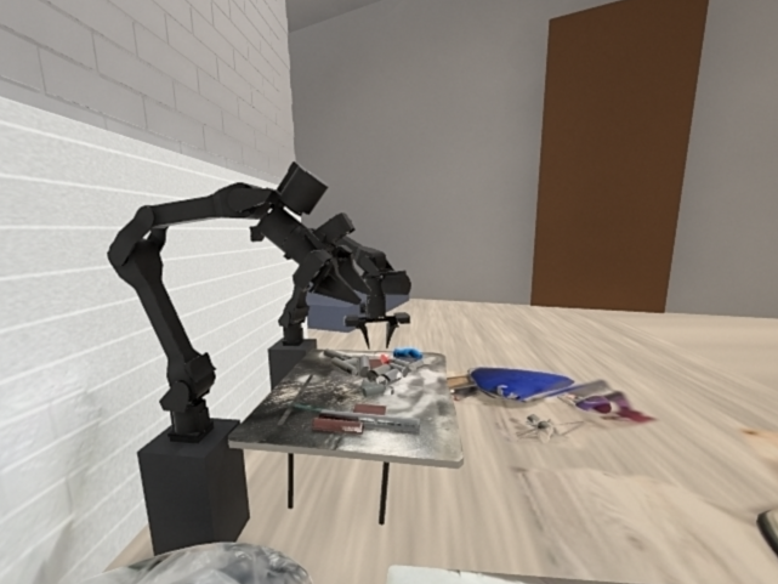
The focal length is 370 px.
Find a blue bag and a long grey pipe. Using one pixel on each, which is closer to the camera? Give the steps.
Blue bag: at (507, 386), depth: about 132.3 cm
Long grey pipe: at (413, 423), depth: about 71.3 cm
Comparison: 71.3 < 132.3
Closer: long grey pipe
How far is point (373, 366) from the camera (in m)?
1.079
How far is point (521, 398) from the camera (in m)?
1.330
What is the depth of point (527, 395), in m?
1.343
